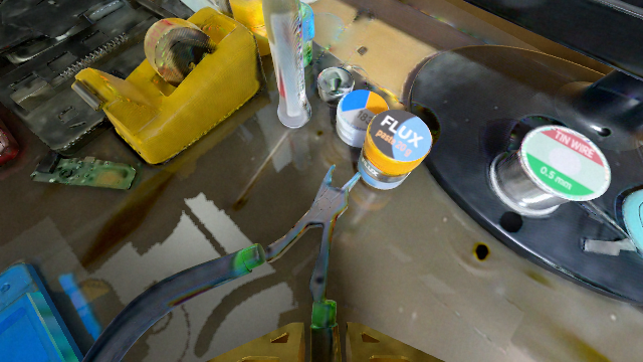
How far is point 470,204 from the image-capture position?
0.468 feet

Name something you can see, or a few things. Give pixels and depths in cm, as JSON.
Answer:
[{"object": "yellow tape dispenser", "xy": [229, 82], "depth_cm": 16.7}, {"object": "round silver metal cup", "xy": [331, 76], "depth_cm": 17.8}, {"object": "white glue tube", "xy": [282, 22], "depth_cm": 10.9}, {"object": "tape roll", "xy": [188, 48], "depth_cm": 15.1}, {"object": "solder wire spool", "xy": [540, 164], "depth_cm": 12.1}]

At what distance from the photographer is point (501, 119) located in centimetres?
16.6

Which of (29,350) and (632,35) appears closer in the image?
(632,35)

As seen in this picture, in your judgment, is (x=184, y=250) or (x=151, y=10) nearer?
(x=184, y=250)

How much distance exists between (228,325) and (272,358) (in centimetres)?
7.7

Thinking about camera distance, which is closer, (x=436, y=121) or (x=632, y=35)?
(x=632, y=35)

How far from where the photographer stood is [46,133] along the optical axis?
159 mm

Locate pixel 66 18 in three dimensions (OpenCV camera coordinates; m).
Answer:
(-0.200, -0.127, 0.191)

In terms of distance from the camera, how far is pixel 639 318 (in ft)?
0.420

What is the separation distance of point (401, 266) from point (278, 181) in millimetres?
89

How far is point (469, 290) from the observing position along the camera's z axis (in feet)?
0.434

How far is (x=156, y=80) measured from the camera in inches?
6.36

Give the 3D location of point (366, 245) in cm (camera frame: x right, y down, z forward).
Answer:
(2.6, 3.8, 14.1)

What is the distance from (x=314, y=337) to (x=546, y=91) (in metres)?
0.225

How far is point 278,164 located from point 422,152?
0.089 metres

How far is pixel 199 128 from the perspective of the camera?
16.5 centimetres

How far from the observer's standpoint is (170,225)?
14.4 cm
